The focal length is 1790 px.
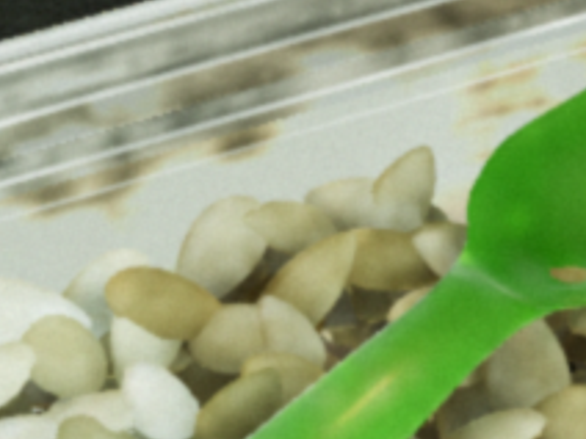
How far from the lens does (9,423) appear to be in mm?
227

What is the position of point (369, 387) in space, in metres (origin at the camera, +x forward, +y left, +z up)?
(0.212, -0.009, -0.020)

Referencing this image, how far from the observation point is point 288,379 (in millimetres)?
227

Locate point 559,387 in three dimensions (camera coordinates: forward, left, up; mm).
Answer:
(226, -34, -21)

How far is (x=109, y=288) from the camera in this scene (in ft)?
0.777

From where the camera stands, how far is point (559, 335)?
248 mm

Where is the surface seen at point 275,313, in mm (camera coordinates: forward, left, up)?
(235, 2, -12)

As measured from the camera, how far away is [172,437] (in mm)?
223

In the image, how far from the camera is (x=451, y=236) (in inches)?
9.52

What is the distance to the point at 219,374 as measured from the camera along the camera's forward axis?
0.788ft

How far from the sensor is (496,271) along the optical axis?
0.758 ft

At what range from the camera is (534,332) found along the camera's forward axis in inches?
8.96

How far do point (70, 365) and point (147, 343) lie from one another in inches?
0.42
